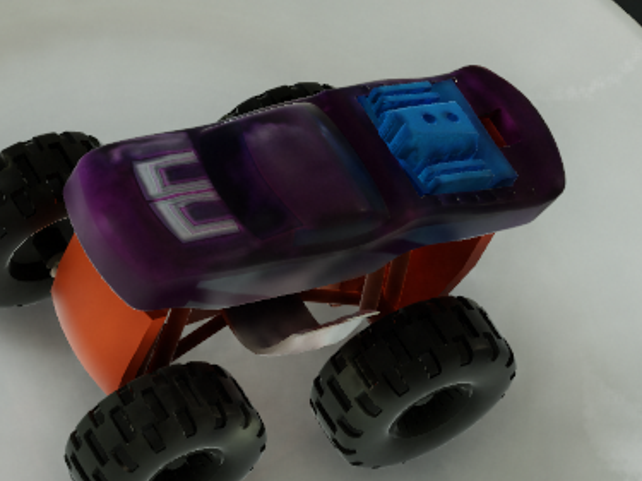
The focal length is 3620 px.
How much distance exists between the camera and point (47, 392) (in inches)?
19.85

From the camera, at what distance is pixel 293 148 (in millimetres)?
482

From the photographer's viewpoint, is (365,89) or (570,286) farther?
(570,286)

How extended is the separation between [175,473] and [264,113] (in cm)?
5.0

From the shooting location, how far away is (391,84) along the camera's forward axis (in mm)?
501

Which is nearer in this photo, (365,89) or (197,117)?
(365,89)

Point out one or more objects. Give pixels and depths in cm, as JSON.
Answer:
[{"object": "toy car", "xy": [261, 187], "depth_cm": 47.7}]

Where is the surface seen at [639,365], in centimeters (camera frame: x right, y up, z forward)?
(4.7, -1.8, 53.3)

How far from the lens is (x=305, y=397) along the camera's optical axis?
517 millimetres

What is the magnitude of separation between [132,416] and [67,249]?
28 mm

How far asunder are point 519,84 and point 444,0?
0.058ft

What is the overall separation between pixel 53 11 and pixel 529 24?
2.90 inches

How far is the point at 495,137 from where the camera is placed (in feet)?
1.651

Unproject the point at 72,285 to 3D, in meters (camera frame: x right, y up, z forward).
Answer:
(-0.034, -0.006, 0.487)

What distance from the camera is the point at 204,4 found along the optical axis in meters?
0.554

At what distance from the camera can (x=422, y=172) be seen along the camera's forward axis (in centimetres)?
49.2

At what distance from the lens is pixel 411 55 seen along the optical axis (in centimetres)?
55.8
